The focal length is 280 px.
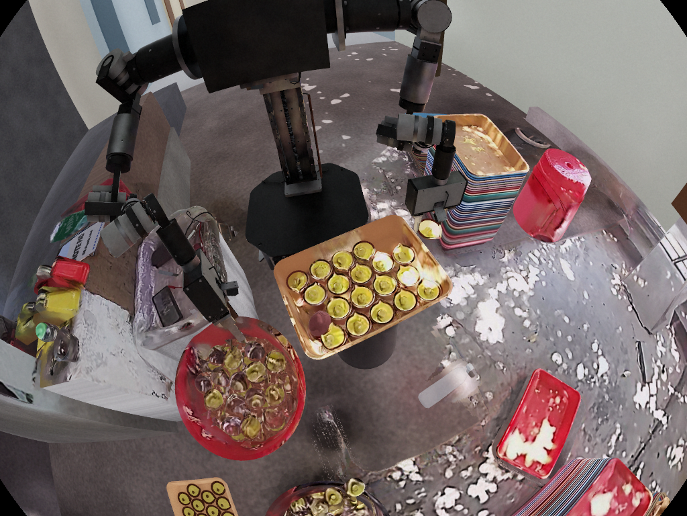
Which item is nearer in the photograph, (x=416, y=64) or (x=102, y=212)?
(x=102, y=212)

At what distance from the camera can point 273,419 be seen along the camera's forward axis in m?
0.68

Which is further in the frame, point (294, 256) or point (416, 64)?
point (294, 256)

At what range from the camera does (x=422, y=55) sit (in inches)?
22.61

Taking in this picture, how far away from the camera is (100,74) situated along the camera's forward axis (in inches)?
17.17

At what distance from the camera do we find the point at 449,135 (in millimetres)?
481

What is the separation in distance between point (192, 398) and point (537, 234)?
1.84 metres

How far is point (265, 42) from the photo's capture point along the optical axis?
0.52 metres

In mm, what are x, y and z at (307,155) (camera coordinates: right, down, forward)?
(-154, -439, 1148)

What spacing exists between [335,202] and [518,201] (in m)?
1.13

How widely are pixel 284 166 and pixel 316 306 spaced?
2.151 feet

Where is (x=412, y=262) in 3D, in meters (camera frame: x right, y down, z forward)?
(0.212, 0.013, 0.841)

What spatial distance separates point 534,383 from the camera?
0.97 m

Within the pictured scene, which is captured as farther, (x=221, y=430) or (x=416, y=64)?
(x=221, y=430)

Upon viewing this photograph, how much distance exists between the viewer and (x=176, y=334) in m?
0.73

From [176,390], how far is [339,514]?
66.9cm

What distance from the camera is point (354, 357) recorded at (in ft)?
3.28
